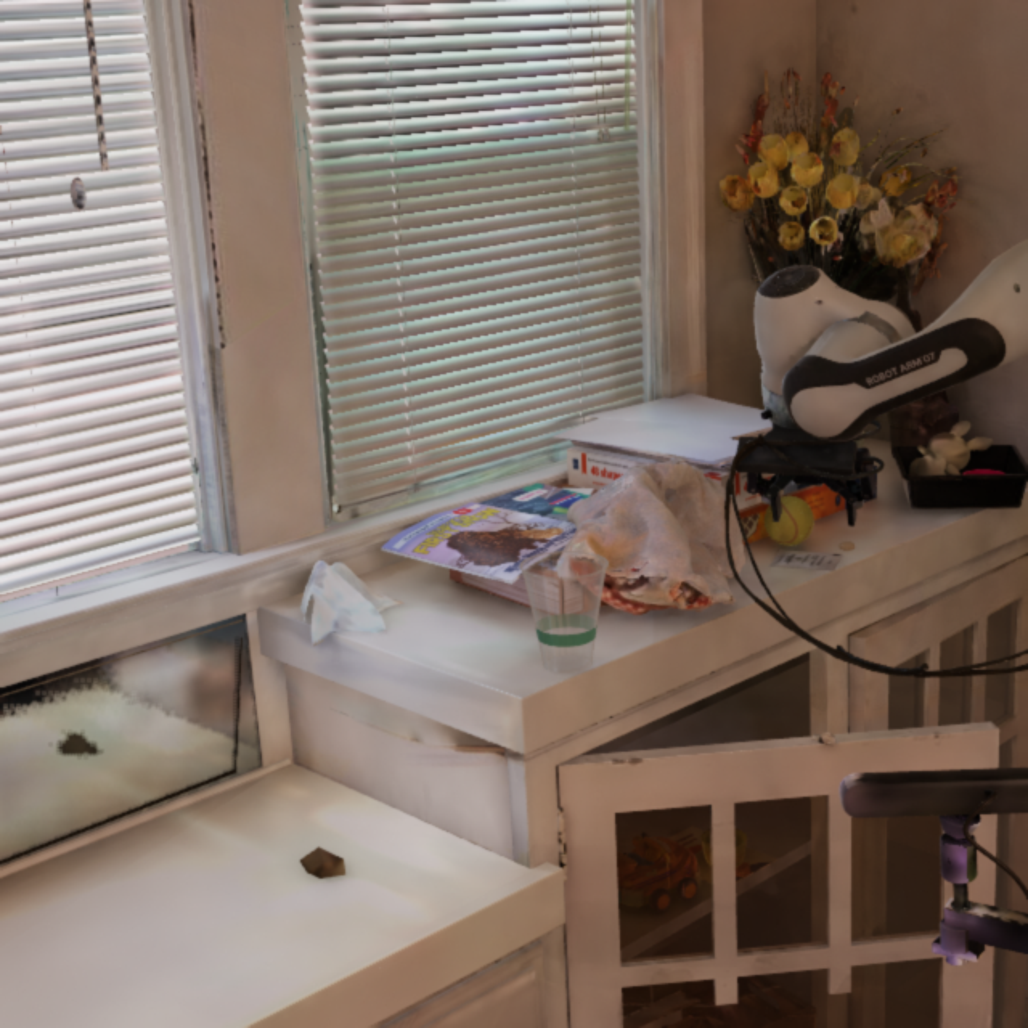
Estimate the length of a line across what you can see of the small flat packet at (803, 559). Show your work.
Physical span ≈ 8.0 cm
Edge pixels: (774, 558), (838, 562)
Span in pixels = sqrt((838 - 774)^2 + (562 - 558)^2) = 64 px
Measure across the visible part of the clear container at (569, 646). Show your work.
Physical span ≈ 13.2 cm
Edge pixels: (563, 551), (563, 673)
Span in pixels = 673 - 551 = 122 px
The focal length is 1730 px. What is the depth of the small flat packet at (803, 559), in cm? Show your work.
Distance from the camera = focal length * physical span / span in pixels = 1730 * 8.0 / 64 = 216.2 cm
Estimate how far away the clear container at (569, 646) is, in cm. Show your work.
Distance from the camera = focal length * physical span / span in pixels = 1730 * 13.2 / 122 = 187.2 cm
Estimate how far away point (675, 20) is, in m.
2.378
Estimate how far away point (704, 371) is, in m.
2.546
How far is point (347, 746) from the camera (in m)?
2.048
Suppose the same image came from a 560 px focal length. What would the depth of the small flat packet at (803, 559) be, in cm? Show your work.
Distance from the camera = focal length * physical span / span in pixels = 560 * 8.0 / 64 = 70.0 cm
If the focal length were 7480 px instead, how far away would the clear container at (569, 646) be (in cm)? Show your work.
Distance from the camera = focal length * physical span / span in pixels = 7480 * 13.2 / 122 = 809.3 cm
